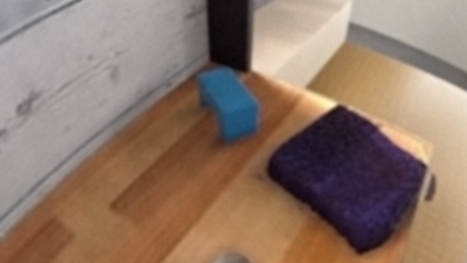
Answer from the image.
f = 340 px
The folded purple cloth at (355, 166) and the blue toy at (231, 118) are 0.101 m apart.
The estimated width of the blue toy is 0.033 m.
Judging by eye, the blue toy is 0.255 m from the camera.
